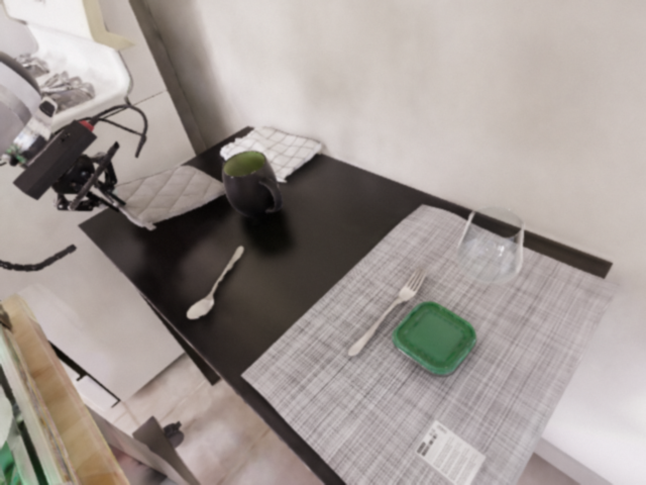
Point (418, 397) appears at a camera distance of 476 millimetres.
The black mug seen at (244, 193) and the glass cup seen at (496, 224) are 434 millimetres apart.
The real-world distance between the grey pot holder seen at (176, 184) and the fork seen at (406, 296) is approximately 570 millimetres.
